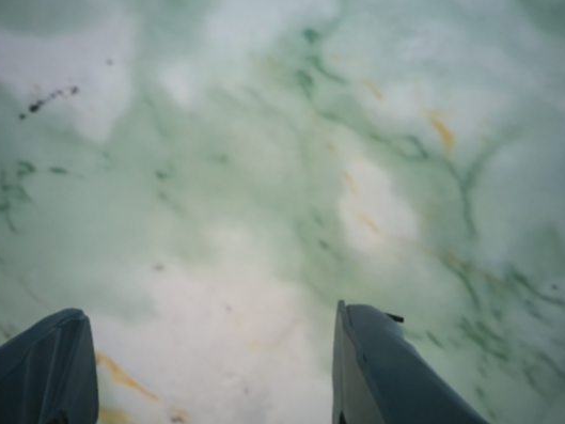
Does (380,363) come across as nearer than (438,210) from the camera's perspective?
Yes

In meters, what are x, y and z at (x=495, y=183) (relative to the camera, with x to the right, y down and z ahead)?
(0.049, -0.007, 0.176)

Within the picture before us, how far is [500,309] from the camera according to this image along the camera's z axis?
176mm

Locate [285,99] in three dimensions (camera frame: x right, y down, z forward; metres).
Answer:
(0.001, -0.026, 0.177)

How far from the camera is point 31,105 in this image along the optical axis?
6.97 inches

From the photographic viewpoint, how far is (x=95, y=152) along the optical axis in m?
0.177

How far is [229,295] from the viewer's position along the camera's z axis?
0.577 ft

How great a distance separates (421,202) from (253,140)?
41mm

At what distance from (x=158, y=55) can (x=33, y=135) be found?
1.35 inches

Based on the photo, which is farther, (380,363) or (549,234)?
(549,234)

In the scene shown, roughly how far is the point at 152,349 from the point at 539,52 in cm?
11.2

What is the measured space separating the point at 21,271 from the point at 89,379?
0.090 metres

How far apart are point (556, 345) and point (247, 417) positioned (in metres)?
0.073

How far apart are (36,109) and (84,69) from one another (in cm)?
1.4

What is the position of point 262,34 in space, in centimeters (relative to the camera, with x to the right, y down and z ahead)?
(-0.5, -4.1, 17.7)

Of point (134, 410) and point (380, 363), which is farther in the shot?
point (134, 410)

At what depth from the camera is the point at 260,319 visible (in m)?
0.176

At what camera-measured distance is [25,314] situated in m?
0.176

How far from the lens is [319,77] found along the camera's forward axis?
177 mm

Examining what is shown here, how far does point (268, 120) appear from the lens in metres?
0.177

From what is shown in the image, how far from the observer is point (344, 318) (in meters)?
0.082
